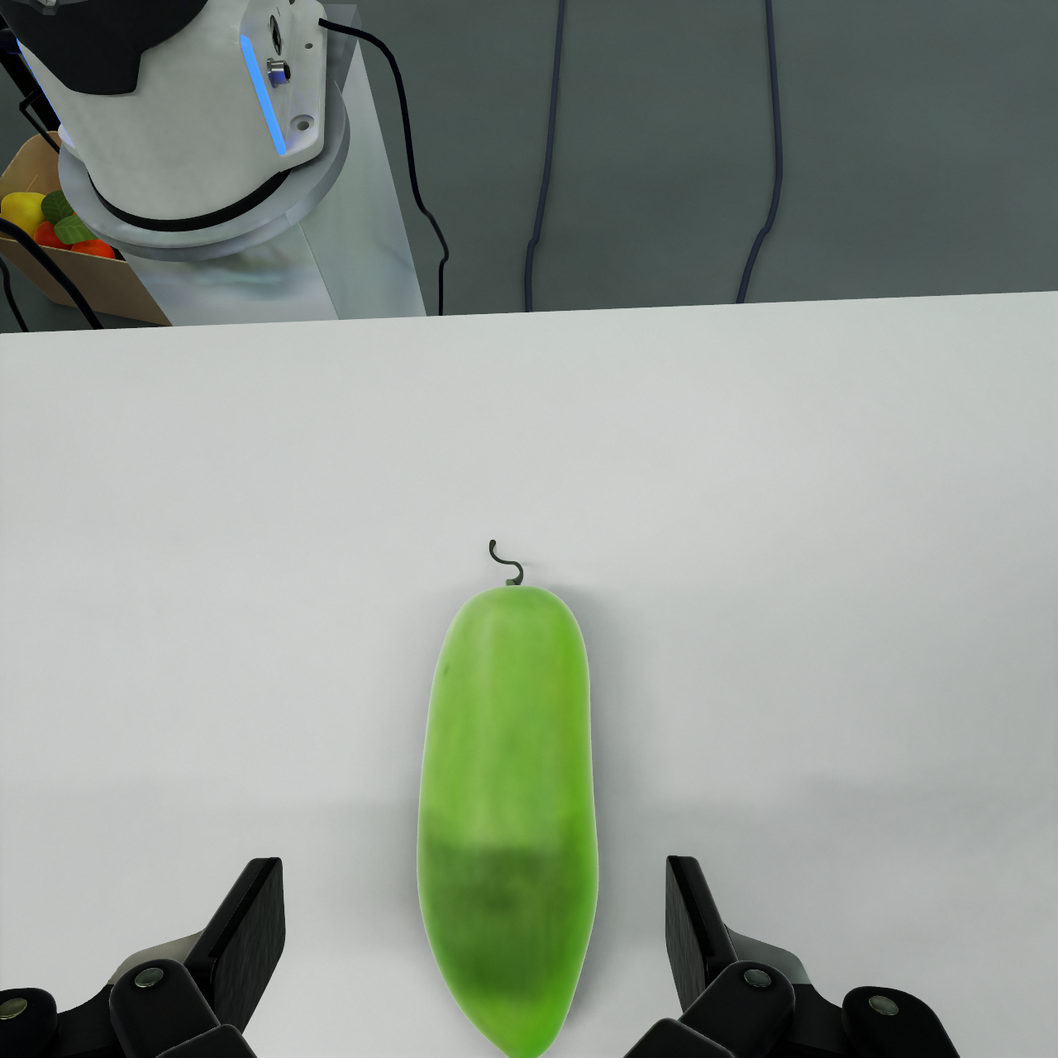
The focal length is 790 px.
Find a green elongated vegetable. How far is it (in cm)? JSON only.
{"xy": [521, 986], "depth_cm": 20.0}
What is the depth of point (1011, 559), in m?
0.279
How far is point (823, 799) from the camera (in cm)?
25.0
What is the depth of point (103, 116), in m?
0.461
